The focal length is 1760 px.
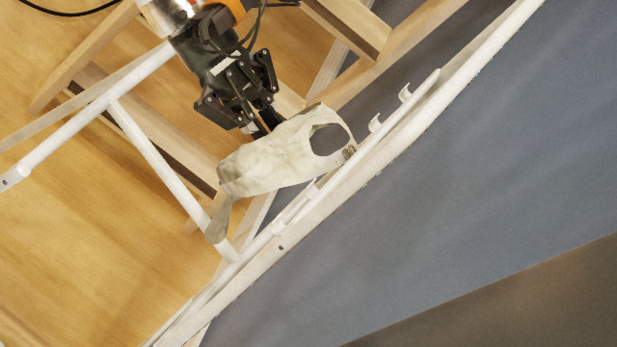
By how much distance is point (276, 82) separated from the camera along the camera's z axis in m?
2.201

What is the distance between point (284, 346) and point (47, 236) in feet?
1.984

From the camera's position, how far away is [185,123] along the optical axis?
3655mm

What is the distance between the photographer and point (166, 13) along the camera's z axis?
2.116 m

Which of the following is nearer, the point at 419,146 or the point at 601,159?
the point at 601,159

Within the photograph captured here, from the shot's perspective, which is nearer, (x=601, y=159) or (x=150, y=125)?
(x=601, y=159)

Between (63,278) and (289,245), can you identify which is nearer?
(289,245)

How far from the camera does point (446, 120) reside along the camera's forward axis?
3112mm

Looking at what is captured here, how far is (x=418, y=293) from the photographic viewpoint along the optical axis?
2711 mm

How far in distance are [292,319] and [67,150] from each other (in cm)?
66.5

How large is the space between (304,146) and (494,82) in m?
1.014

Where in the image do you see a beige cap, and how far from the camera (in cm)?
(281, 148), 209.8 cm

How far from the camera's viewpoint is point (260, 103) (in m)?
2.195

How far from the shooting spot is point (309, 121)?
6.977 feet

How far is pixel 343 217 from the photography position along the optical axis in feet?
10.525

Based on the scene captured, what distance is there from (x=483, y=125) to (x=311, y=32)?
1.065 metres

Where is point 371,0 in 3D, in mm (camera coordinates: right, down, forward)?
(143, -393, 3982)

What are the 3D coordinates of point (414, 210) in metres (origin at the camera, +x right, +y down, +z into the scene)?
(0.178, 0.062, 2.953)

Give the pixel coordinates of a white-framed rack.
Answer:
(415, 121)
